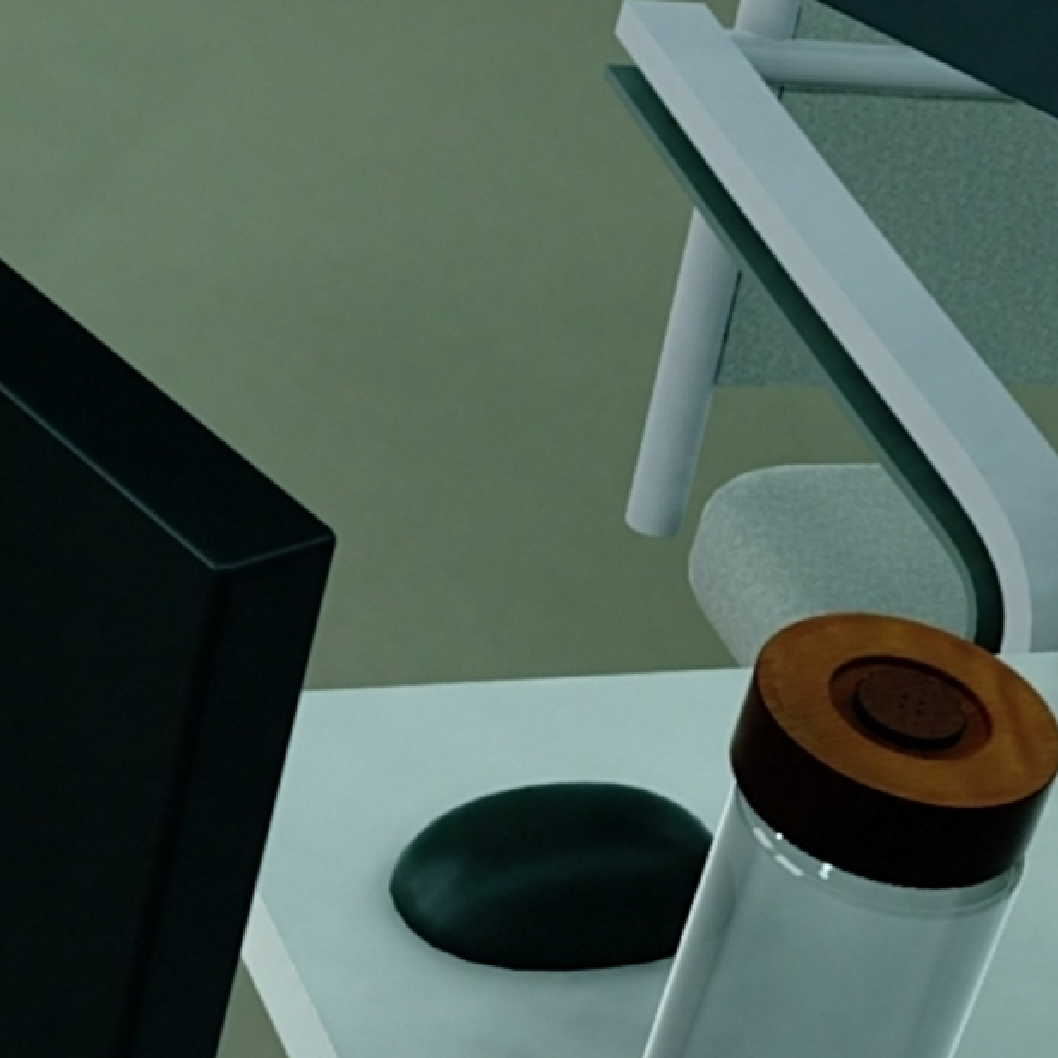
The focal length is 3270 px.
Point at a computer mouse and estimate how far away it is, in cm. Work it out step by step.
Position in the image: (510, 904)
Endpoints: (552, 781), (552, 970)
Apparent size = 970 - 781 = 189 px
Actual size ≈ 5.9 cm
Depth = focal length * actual size / apparent size = 3270 * 5.9 / 189 = 102.1 cm
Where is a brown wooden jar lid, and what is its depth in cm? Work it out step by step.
Position in the image: (829, 733)
Endpoints: (743, 701), (1046, 802)
Apparent size = sqrt((1046 - 743)^2 + (802 - 701)^2) = 319 px
Actual size ≈ 7.7 cm
Depth = focal length * actual size / apparent size = 3270 * 7.7 / 319 = 78.9 cm
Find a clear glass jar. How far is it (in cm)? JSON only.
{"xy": [782, 991], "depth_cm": 80.8}
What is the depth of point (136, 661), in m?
0.42
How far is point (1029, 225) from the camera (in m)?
1.86
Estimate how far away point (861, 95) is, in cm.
176.0
